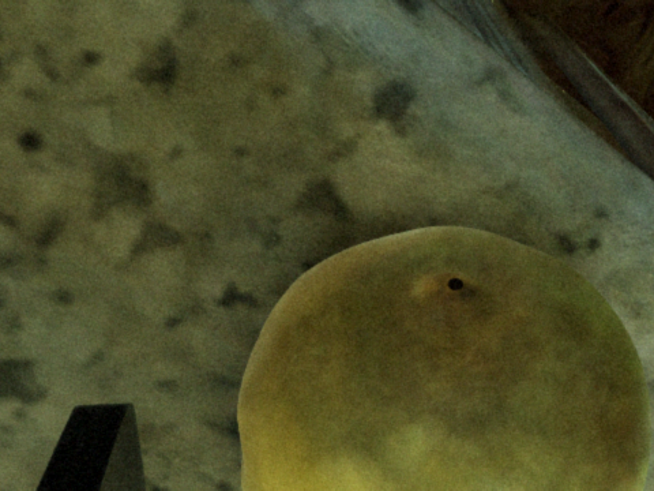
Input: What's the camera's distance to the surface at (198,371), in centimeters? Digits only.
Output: 16.7
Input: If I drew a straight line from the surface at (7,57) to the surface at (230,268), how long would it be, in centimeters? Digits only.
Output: 4.7
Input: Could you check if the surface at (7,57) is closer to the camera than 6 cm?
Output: No
